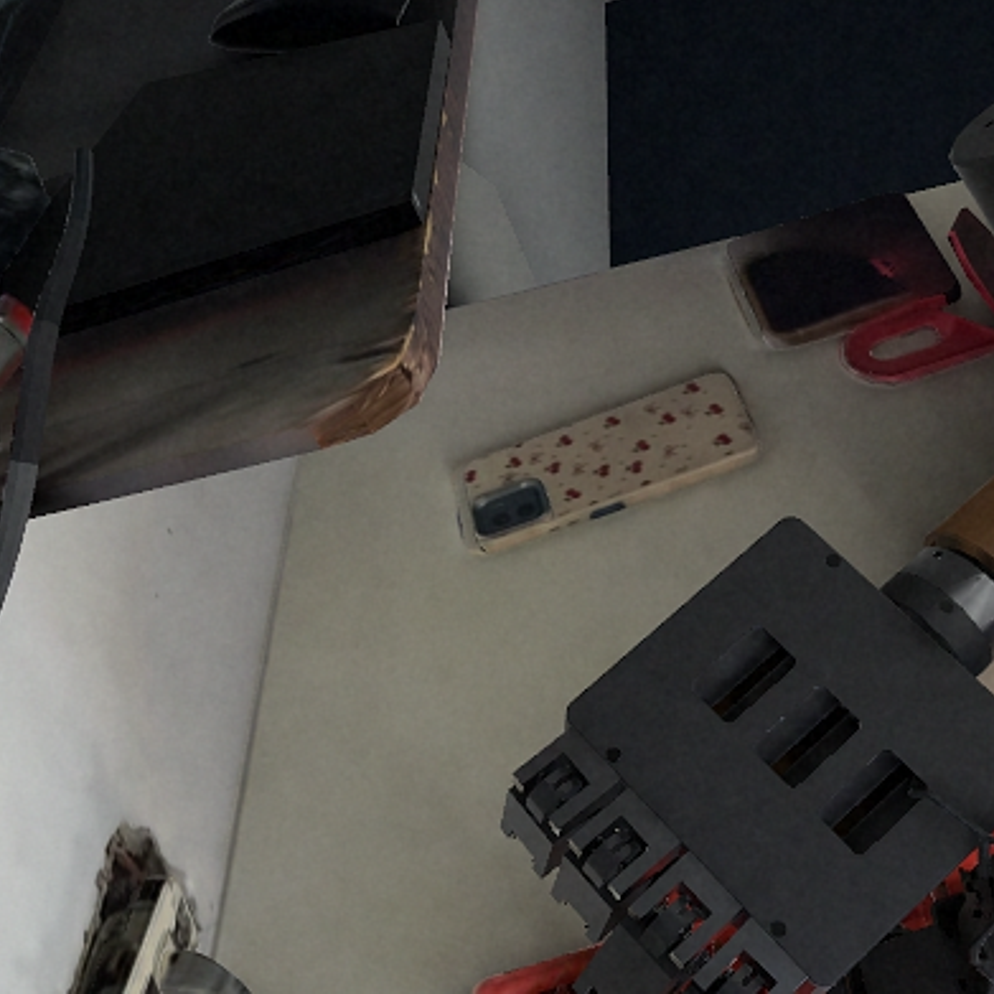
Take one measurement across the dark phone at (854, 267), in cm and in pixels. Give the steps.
Physical span: about 11.3 cm
Opposite edges: (747, 300), (935, 243)
Apparent span = sqrt((935 - 747)^2 + (300 - 243)^2) = 196 px
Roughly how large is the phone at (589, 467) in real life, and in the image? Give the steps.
Physical span: about 17.0 cm
Opposite edges: (470, 508), (747, 414)
Apparent span = sqrt((747 - 470)^2 + (508 - 414)^2) = 293 px
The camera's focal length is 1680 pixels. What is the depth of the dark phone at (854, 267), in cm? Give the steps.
Distance from the camera = focal length * physical span / apparent span = 1680 * 11.3 / 196 = 96.9 cm
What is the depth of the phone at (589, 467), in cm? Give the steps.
Distance from the camera = focal length * physical span / apparent span = 1680 * 17.0 / 293 = 97.5 cm
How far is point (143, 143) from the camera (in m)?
0.567
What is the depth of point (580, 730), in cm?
59.9
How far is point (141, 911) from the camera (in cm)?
77.9
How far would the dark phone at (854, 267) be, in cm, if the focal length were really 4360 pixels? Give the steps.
Distance from the camera = focal length * physical span / apparent span = 4360 * 11.3 / 196 = 251.4 cm
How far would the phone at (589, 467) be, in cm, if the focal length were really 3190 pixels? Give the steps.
Distance from the camera = focal length * physical span / apparent span = 3190 * 17.0 / 293 = 185.1 cm
